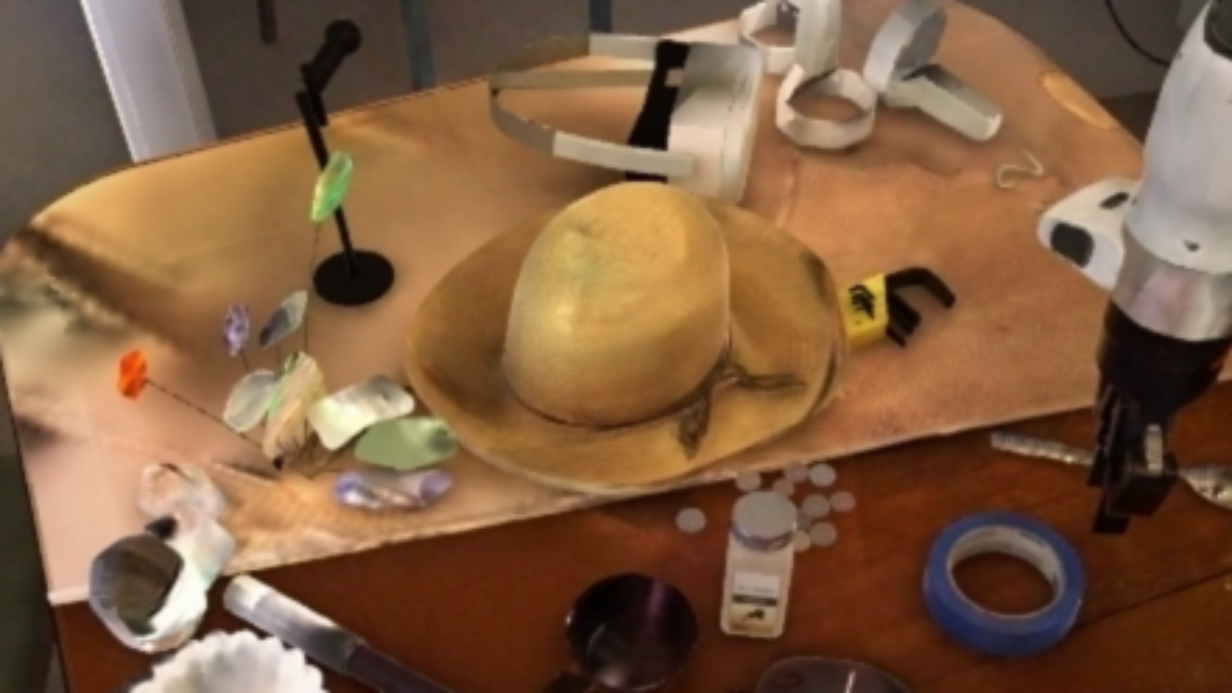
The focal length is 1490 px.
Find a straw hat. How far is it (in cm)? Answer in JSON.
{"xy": [680, 333], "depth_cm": 108.3}
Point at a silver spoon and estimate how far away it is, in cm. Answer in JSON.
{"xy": [1208, 476], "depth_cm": 109.9}
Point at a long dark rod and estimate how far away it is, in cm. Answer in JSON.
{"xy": [328, 649], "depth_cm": 100.2}
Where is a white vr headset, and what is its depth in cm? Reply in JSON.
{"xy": [699, 132], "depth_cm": 126.4}
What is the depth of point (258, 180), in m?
1.36
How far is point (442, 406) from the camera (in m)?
1.15
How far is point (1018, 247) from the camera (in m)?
1.29
